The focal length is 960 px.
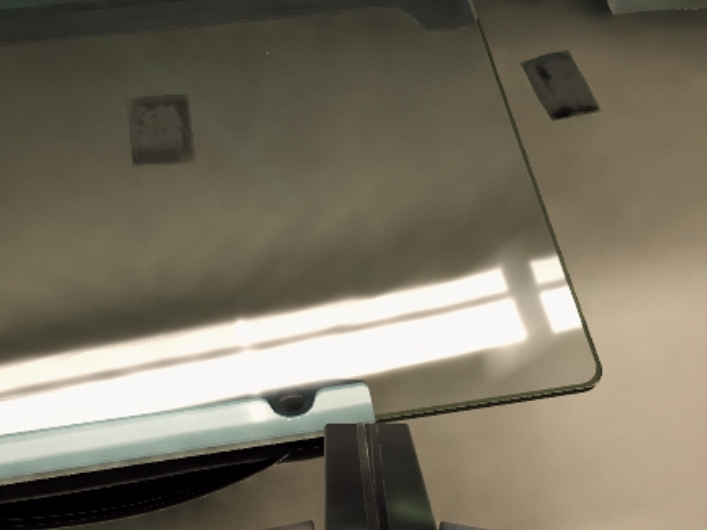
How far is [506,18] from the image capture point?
340 mm

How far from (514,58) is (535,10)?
0.03 m

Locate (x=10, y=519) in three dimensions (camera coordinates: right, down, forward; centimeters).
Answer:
(-8.0, 6.0, 22.4)

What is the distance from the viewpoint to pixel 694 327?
0.28 metres

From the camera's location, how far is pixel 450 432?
262mm

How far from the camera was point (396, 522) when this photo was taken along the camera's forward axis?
3.95 inches

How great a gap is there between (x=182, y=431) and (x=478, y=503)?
0.09 m

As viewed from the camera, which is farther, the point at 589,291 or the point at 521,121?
the point at 521,121

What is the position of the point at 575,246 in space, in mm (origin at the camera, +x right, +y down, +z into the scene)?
(68, -6, 294)

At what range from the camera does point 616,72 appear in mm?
330

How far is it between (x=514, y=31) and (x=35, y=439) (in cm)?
21.7

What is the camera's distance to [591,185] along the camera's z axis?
30.6 centimetres

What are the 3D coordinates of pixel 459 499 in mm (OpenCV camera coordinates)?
(28, 61, 253)

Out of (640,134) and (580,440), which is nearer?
(580,440)

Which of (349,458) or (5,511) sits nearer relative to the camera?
(349,458)

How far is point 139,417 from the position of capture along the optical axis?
0.21 m

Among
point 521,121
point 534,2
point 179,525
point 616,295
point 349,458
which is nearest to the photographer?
point 349,458

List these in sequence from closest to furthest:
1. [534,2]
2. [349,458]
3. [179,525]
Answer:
[349,458] < [179,525] < [534,2]

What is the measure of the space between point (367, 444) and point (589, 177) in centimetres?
20.6

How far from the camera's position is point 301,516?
0.25 metres

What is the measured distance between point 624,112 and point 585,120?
0.047 ft

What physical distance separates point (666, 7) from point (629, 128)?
49mm

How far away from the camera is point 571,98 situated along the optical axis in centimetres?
32.3
